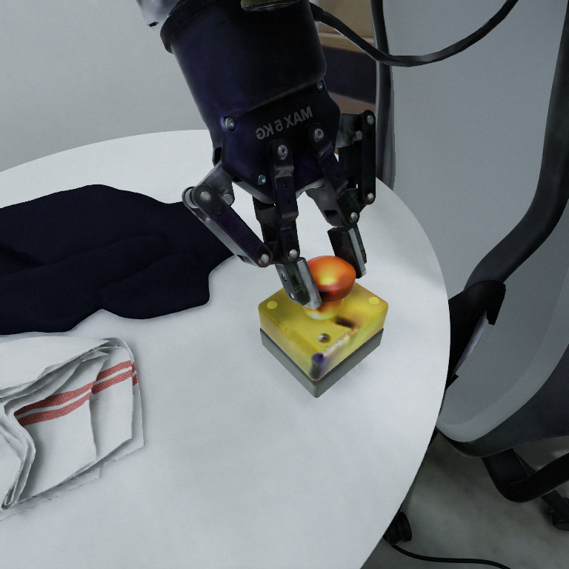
Query: Next: pixel [29, 448] or pixel [185, 190], which is closer to the camera? Use a full sentence.
Result: Between pixel [29, 448] and pixel [185, 190], the one more in the foreground is pixel [185, 190].
Query: For this image, is the stop button at [344, 321] less than 500 millimeters away from the camera? (Y/N)
Result: Y.
Query: Nearer to camera: pixel [244, 535], or pixel [453, 504]? Use a full sentence.
Result: The nearer to the camera, of pixel [244, 535] and pixel [453, 504], is pixel [244, 535].
Query: When you look at this photo, can you tell me which of the two, pixel [173, 398] or pixel [132, 78], is positioned farther away from the camera that took it? Use a full sentence.
Result: Between pixel [173, 398] and pixel [132, 78], the one lying at greater depth is pixel [132, 78].
Query: Give the depth of pixel [273, 388] relative to the camera. I need it in millimeters. Use a full sentence.
Result: From the lens, pixel [273, 388] is about 339 millimeters away.
Query: Please give distance of pixel [244, 535] from the stop button at [344, 321]. I need it in millimeters. Use a full sentence.
Result: distance from pixel [244, 535] to the stop button at [344, 321] is roughly 175 millimeters
Query: how far apart pixel [29, 448] and pixel [173, 398]
I need it in millimeters. Use a full sentence.
Result: Going straight from pixel [29, 448] to pixel [173, 398] covers 116 millimeters.
